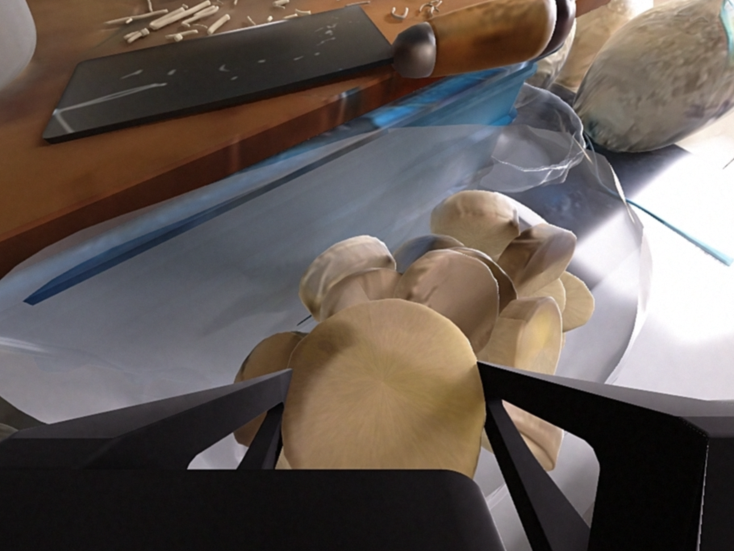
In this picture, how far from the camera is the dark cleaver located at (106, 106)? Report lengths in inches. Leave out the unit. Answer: 5.3
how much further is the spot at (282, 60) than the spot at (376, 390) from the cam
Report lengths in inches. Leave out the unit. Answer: 1.9
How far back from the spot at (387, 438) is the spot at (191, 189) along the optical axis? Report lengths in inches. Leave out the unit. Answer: 1.5
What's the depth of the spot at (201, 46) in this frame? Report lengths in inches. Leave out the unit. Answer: 6.4
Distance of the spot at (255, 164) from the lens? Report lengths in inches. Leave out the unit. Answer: 5.5
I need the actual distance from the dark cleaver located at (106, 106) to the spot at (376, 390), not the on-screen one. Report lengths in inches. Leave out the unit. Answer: 7.2
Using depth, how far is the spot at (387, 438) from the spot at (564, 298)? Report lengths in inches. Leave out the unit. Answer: 9.4
